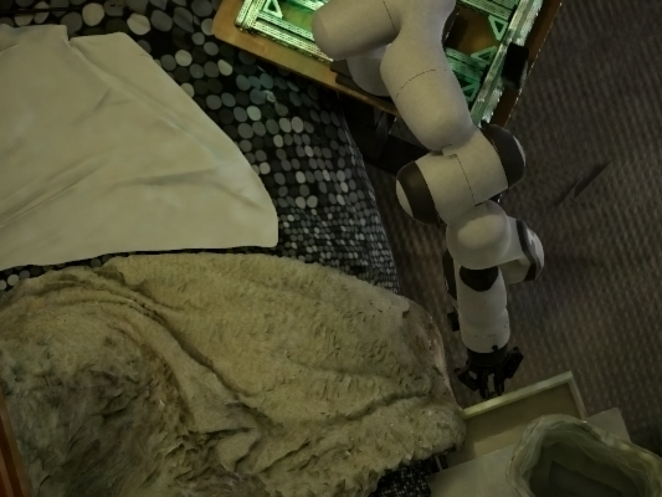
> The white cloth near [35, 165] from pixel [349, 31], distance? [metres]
0.74
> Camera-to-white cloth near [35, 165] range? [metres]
4.26
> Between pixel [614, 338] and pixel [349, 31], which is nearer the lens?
pixel [349, 31]
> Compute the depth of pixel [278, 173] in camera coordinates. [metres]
4.29
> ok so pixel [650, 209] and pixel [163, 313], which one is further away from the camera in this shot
pixel [650, 209]
